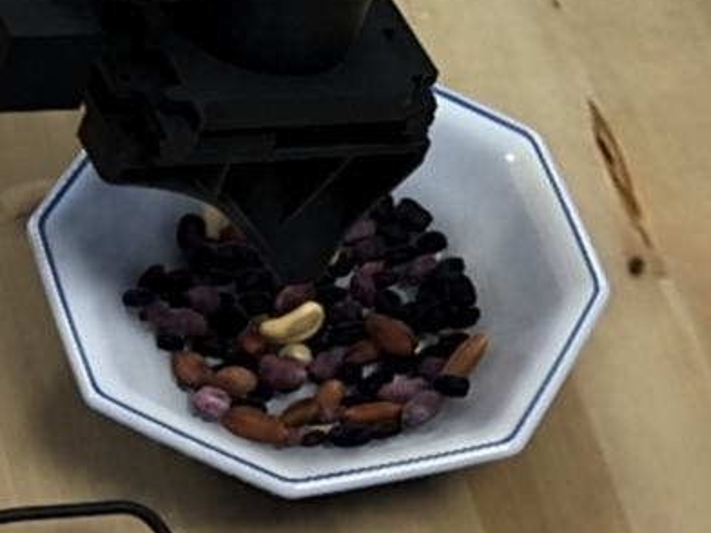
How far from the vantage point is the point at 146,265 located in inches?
37.18

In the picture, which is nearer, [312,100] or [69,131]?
[312,100]

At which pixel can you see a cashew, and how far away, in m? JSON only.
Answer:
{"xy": [307, 319], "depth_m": 0.933}

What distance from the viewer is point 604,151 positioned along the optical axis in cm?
102.1

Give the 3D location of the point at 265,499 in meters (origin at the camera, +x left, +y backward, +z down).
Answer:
(0.027, -0.915, 0.071)

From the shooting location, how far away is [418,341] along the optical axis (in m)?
0.937

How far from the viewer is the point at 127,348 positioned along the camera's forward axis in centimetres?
91.1

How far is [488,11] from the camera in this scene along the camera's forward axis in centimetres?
105.9

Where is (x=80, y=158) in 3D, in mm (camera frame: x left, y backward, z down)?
(85, -931, -33)

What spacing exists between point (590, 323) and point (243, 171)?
0.125m

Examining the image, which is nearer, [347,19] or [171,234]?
[347,19]

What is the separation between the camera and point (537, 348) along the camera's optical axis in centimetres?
90.7

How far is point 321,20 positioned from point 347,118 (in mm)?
32

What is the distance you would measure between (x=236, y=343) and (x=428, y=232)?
7.2 cm

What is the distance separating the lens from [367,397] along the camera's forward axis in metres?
0.933

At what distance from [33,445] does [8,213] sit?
3.71 inches

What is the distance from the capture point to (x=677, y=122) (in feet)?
3.388
